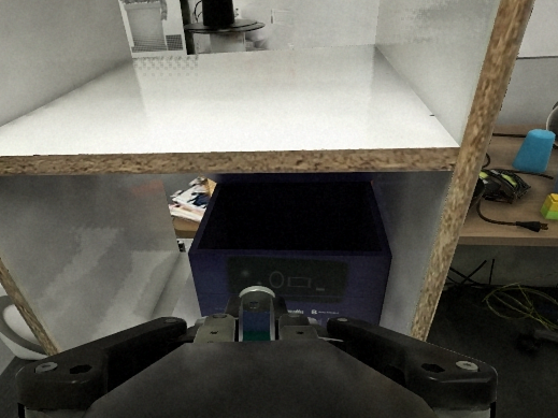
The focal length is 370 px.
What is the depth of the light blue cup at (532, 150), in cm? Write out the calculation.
Physical span ≈ 10.6 cm
Edge pixels: (527, 171), (539, 129)
Apparent span = √((539 - 527)² + (171 - 129)²) = 44 px
Distance = focal length × physical span / apparent span = 370 × 10.6 / 44 = 89.1 cm
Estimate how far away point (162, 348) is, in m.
0.137
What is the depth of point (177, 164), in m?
0.199
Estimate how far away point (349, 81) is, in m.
0.289
